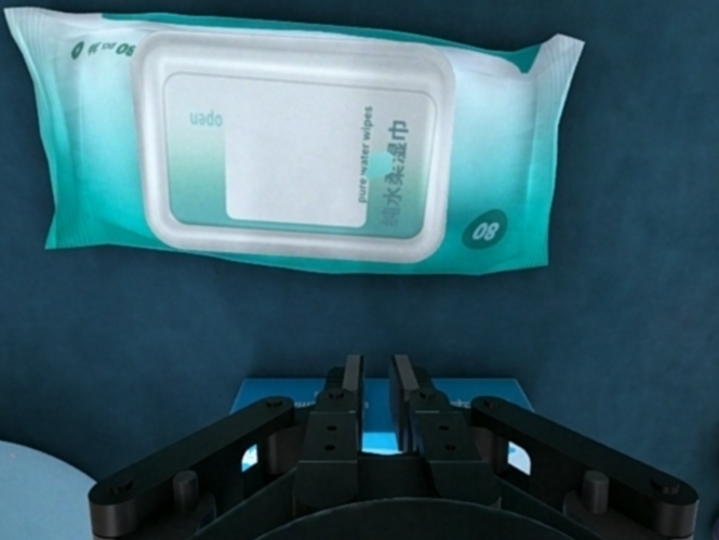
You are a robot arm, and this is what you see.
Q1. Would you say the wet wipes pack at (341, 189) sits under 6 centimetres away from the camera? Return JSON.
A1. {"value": false}

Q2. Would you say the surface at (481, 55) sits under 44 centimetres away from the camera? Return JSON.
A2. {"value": true}

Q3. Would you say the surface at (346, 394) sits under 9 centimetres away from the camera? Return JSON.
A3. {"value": false}

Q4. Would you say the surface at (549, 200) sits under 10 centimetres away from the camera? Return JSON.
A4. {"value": false}

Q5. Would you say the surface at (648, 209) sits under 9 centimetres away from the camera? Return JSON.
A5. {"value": false}

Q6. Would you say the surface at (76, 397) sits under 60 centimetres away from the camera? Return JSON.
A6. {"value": true}

